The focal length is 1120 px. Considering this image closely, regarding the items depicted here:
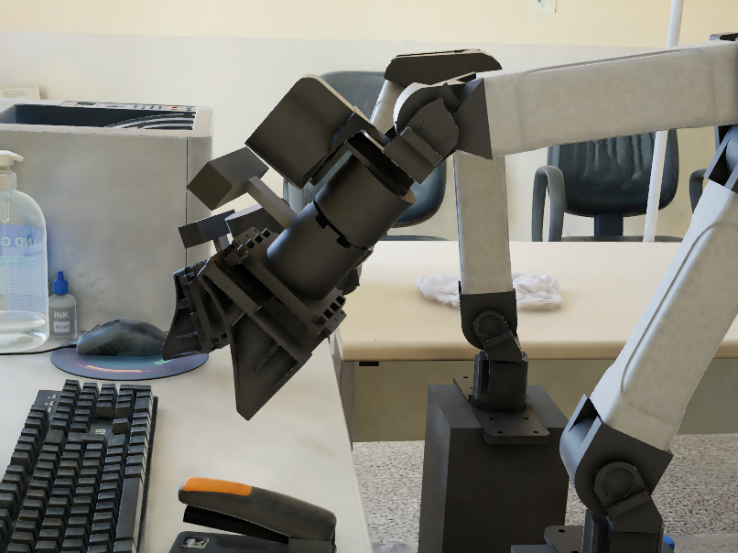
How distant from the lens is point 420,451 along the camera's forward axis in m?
2.992

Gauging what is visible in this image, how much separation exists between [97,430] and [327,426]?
24.1cm

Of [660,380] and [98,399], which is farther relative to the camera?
[98,399]

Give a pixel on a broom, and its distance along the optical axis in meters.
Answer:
(655,173), 2.060 meters

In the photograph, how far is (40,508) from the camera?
0.910 meters

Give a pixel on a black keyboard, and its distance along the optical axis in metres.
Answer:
[75, 464], 1.000 metres

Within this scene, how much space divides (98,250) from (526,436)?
61.9 cm

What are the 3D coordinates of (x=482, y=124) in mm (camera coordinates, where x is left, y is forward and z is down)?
(-79, 775, -105)

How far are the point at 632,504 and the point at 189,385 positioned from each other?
24.52 inches

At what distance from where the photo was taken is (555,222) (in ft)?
10.201

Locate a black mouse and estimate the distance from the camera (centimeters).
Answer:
(132, 343), 136.9 centimeters

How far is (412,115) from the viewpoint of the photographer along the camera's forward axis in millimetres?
773

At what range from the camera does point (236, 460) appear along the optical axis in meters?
1.097

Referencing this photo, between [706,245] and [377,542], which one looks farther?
[377,542]

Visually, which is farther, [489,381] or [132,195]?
[132,195]

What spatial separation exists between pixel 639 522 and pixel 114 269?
33.48 inches

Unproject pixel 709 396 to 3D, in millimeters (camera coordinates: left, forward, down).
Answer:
(-617, 2018, 219)

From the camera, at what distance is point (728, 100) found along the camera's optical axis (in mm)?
773

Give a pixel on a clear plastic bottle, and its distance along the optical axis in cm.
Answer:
[5, 228], 134.3 cm

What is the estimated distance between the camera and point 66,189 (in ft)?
4.707

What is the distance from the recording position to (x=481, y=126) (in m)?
0.775
